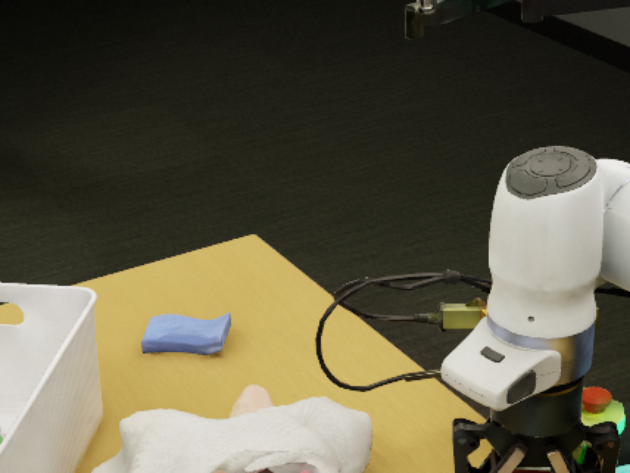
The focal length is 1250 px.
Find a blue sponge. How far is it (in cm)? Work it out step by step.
Location: (178, 326)
Endpoints: (144, 335), (227, 333)
Apparent span = sqrt((227 - 144)^2 + (335 - 333)^2) = 83 px
Physical span: about 10.7 cm
Distance from the camera = focal length * physical span / apparent span = 1250 * 10.7 / 83 = 161.1 cm
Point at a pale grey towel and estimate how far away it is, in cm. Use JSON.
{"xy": [299, 432], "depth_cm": 126.4}
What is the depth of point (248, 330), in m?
1.612
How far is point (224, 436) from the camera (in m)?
1.243
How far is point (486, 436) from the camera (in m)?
1.075
